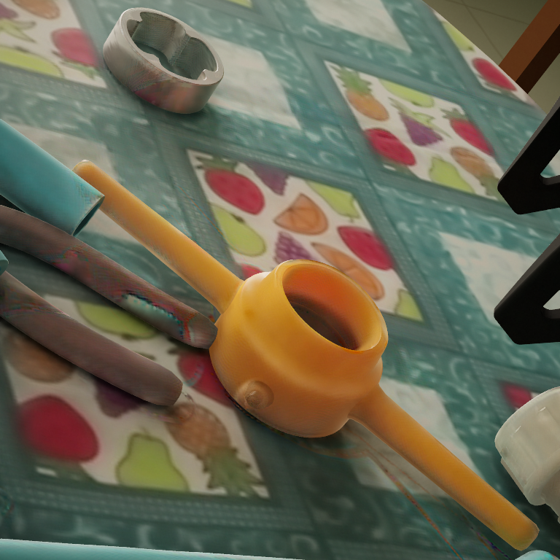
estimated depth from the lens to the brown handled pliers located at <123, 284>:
58.3 cm.
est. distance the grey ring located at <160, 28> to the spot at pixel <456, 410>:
21.0 cm.
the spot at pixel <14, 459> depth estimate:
50.6 cm.
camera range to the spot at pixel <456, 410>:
65.4 cm.
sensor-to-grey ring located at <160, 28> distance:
72.8 cm.
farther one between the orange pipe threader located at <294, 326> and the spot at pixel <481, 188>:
The spot at pixel <481, 188>.
